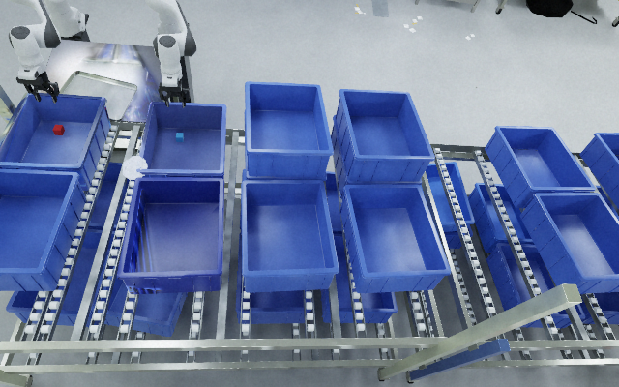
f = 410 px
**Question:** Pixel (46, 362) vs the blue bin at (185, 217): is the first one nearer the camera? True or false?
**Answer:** False.

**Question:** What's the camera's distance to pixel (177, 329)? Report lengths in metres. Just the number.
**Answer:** 2.37

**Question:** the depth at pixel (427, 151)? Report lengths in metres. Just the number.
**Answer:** 1.87

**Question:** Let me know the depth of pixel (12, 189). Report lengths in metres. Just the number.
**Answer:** 1.77

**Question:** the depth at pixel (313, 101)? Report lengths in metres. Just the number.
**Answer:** 2.11

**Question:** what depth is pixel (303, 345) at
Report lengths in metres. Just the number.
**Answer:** 1.57

